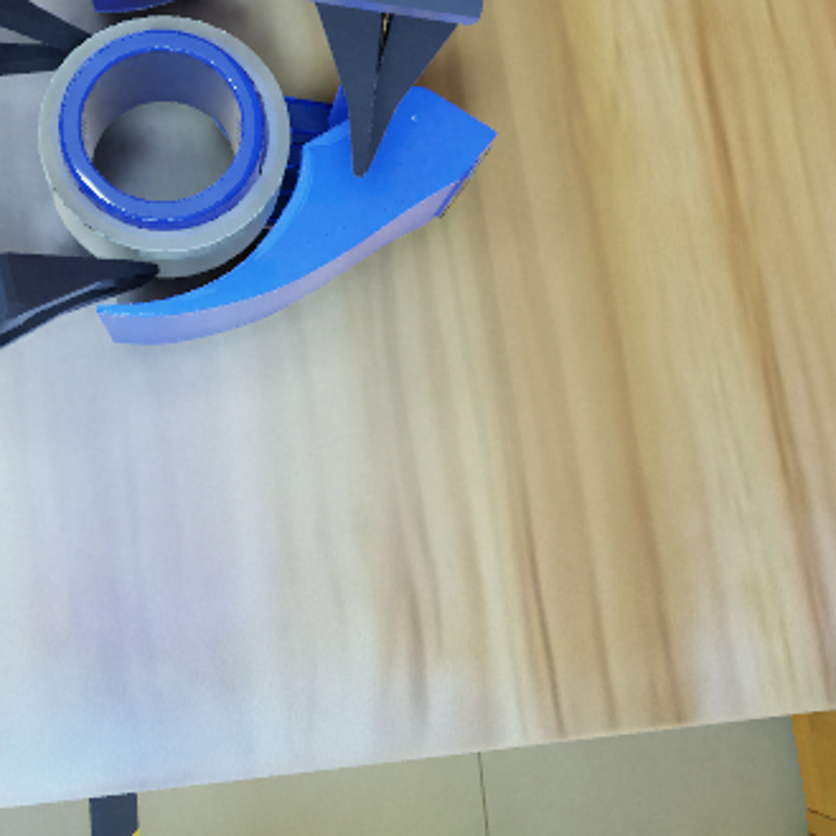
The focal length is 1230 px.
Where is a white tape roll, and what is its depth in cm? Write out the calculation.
Location: (189, 252)
Edges: (40, 104), (281, 181)
Apparent span = √((281 − 40)² + (181 − 104)²) = 253 px
Real span ≈ 9.0 cm
Depth = focal length × real span / apparent span = 1230 × 9.0 / 253 = 43.8 cm
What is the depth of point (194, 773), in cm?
44.7
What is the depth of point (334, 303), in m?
0.478
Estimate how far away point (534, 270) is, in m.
0.479
